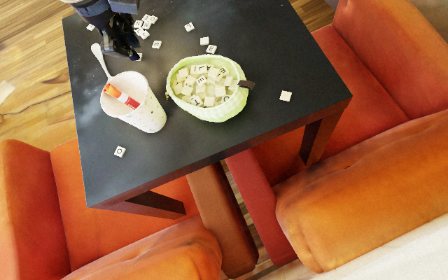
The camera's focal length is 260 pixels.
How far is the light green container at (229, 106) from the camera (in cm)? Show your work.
Actual span ≈ 12.2 cm
Edges: (192, 114), (225, 57)
Span in pixels = √((225 − 192)² + (114 − 57)²) = 66 px
Distance = focal length × actual span ÷ span in pixels = 260 × 12.2 ÷ 66 = 48.1 cm
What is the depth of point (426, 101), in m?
0.80
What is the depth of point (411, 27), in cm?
76.1
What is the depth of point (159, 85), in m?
0.57
